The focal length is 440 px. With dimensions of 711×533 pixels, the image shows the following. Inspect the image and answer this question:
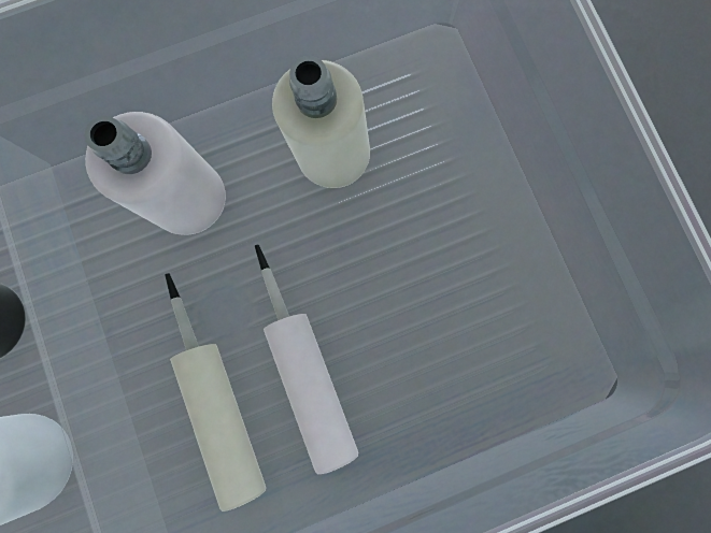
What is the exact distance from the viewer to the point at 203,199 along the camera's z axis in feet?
0.541

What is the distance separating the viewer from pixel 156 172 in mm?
145

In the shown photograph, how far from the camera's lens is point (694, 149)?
169 mm

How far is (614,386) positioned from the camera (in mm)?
153

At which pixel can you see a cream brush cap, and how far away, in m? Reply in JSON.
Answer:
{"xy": [210, 425], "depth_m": 0.148}

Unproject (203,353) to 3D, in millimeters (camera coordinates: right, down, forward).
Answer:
(-52, 31, 156)

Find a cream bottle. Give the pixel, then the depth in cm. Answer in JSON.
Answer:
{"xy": [329, 107], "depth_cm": 14.2}

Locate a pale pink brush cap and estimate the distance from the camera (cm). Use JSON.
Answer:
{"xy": [320, 407], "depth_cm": 14.6}

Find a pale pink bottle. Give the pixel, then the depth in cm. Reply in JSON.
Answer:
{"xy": [132, 158], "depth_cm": 14.1}

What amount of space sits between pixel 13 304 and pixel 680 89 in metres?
0.275

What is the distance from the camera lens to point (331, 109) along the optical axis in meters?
0.143

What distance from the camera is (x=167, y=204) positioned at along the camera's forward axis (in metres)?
0.152

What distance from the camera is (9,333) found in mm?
172

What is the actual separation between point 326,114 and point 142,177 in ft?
0.197

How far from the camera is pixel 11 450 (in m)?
0.143

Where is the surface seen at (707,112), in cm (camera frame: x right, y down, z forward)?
(14.5, -6.3, 17.2)
